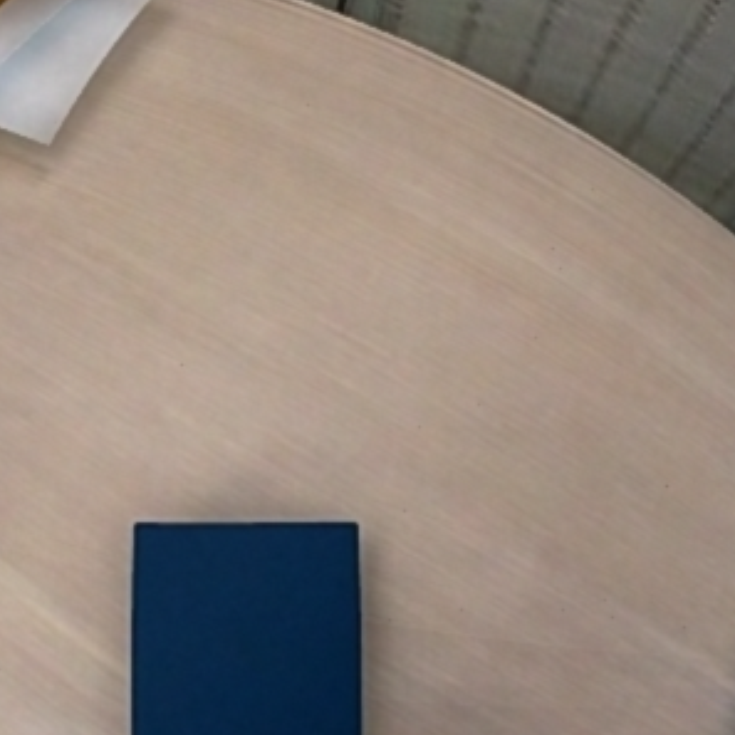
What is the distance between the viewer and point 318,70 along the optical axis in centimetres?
24.7

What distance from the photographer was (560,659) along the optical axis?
168 mm

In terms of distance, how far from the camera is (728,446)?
0.208m

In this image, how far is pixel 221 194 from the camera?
8.38 inches

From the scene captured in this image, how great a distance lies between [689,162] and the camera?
23.97 inches

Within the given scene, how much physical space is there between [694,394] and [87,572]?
0.209 metres

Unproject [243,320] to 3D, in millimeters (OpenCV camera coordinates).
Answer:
(-38, -15, 194)

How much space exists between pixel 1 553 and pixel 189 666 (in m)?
0.074

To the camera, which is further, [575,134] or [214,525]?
[575,134]

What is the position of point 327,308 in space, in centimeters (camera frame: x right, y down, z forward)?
(-1.2, -1.9, 20.1)

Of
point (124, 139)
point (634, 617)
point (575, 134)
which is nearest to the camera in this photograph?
point (634, 617)

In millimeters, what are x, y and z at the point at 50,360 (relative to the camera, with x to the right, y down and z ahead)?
(-96, -4, 179)

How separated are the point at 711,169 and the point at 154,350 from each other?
650mm

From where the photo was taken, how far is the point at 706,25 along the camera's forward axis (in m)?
0.456

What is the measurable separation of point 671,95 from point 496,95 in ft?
1.290

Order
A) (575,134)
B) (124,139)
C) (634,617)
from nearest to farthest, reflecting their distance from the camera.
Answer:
(634,617)
(124,139)
(575,134)

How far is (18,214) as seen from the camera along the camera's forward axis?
0.652 ft

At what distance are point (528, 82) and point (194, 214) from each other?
453 mm

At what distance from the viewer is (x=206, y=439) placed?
17.7 cm

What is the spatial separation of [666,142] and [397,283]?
1.735 feet

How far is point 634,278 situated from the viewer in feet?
0.750
